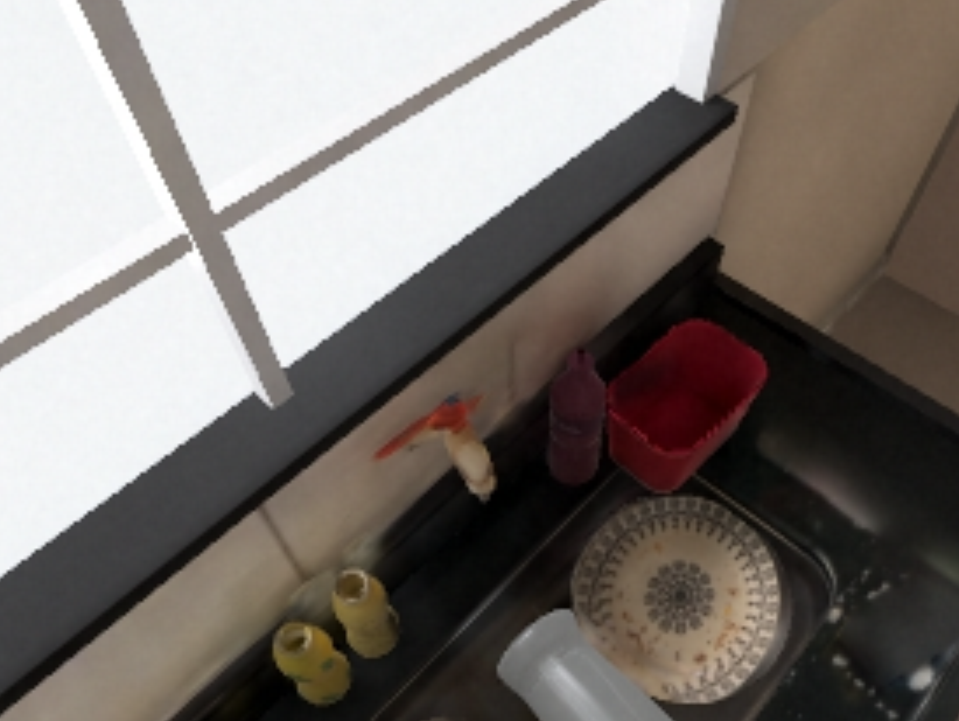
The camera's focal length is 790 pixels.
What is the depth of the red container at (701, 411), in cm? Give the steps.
Real size ≈ 21.6 cm
Opposite edges: (616, 463), (739, 339)
Size in pixels = √((739 − 616)² + (463 − 339)²) = 175 px
Distance from the camera = focal length × real size / size in pixels = 790 × 21.6 / 175 = 97.5 cm
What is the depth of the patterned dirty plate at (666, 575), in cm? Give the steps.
Real size ≈ 26.8 cm
Opposite edges: (604, 518), (762, 676)
Size in pixels = √((762 − 604)² + (676 − 518)²) = 223 px
Distance from the camera = focal length × real size / size in pixels = 790 × 26.8 / 223 = 94.9 cm
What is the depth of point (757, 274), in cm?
145.7
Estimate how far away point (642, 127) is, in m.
0.843
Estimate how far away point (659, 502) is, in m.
1.042
